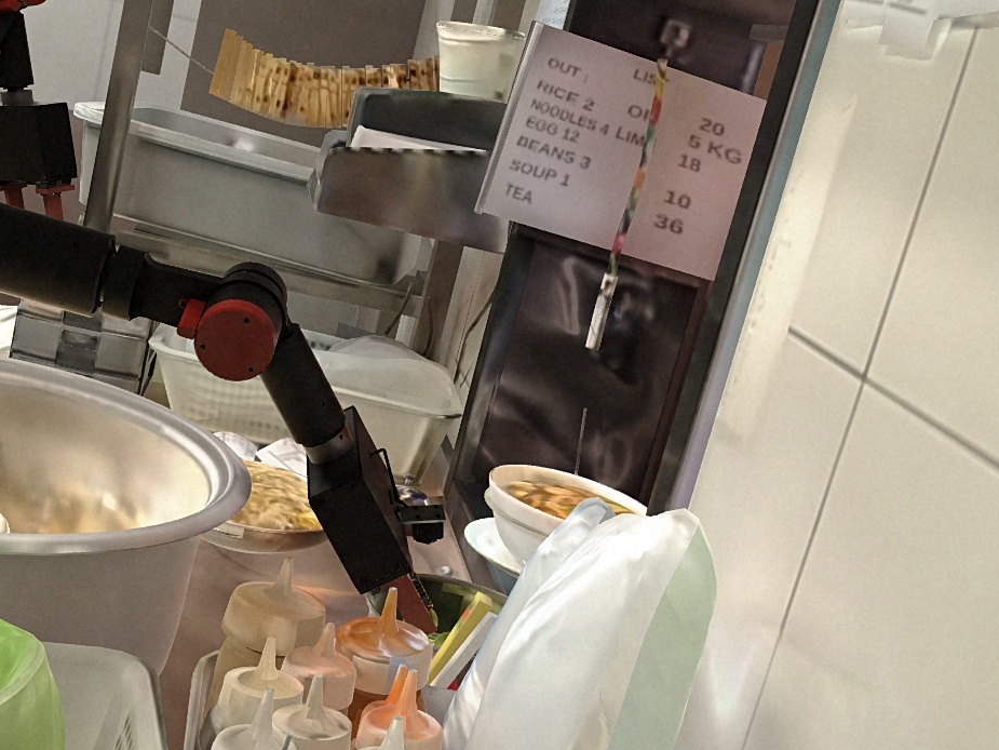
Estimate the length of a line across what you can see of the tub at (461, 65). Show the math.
Real size ≈ 9.6 cm
Opposite edges: (439, 59), (514, 70)
Apparent size = √((514 − 439)² + (70 − 59)²) = 76 px
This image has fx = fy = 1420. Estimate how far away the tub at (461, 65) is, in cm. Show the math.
Depth = focal length × real size / apparent size = 1420 × 9.6 / 76 = 179.4 cm
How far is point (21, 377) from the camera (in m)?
1.274
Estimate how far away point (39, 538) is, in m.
0.911
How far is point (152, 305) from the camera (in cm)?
99.1
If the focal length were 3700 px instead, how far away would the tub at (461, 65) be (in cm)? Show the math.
Depth = focal length × real size / apparent size = 3700 × 9.6 / 76 = 467.4 cm
